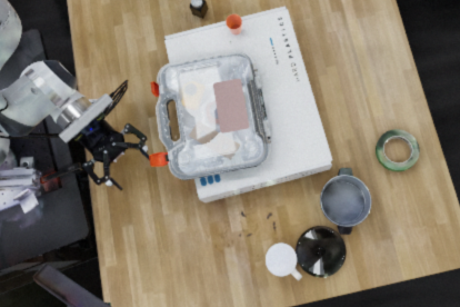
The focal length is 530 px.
Where along the depth axis is the gray pot, counting from the camera, in meters? Answer: 1.35
Width across the green tape roll seen at column 412, row 146, please. (in meters) Answer: 0.10
What's the z-distance of the black round lid seen at column 319, row 241 from the camera, in meters? Answer: 1.31
Determine the physical width of the gray pot. (in meters) Answer: 0.13
what depth is the green tape roll seen at column 412, row 146 at
(in meters) Answer: 1.36
